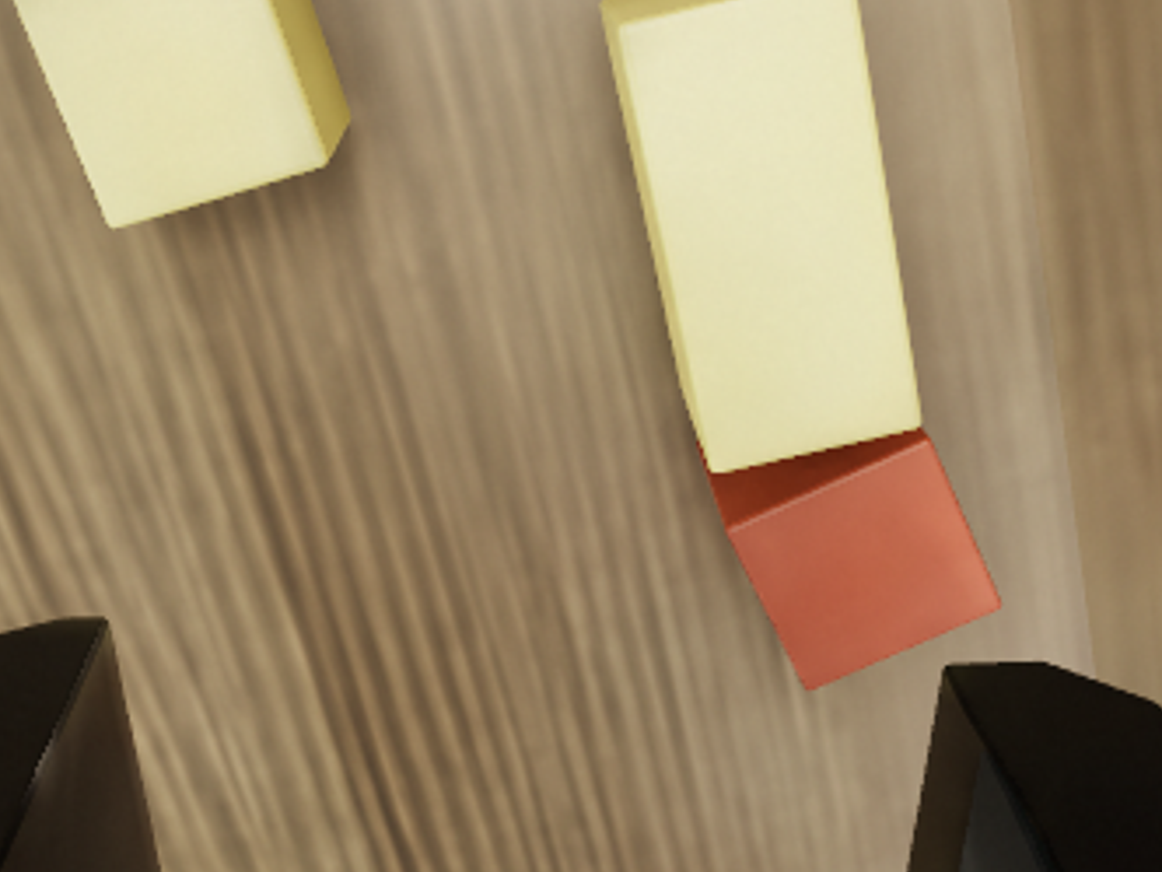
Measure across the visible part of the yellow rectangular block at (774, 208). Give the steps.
Physical span ≈ 3.0 cm
Edge pixels: (647, 236), (885, 185)
Apparent span = √((885 - 647)² + (236 - 185)²) = 243 px
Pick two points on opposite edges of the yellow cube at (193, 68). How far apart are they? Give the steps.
Physical span ≈ 3.4 cm
Edge pixels: (63, 112), (317, 27)
Apparent span = √((317 - 63)² + (112 - 27)²) = 268 px
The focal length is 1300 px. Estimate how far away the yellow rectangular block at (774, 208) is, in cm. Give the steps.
Depth = focal length · physical span / apparent span = 1300 · 3.0 / 243 = 16.0 cm
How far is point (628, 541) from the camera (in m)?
0.203
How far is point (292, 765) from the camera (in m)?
0.213
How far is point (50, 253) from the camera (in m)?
0.185
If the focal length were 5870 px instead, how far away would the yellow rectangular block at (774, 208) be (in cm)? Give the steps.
Depth = focal length · physical span / apparent span = 5870 · 3.0 / 243 = 72.5 cm
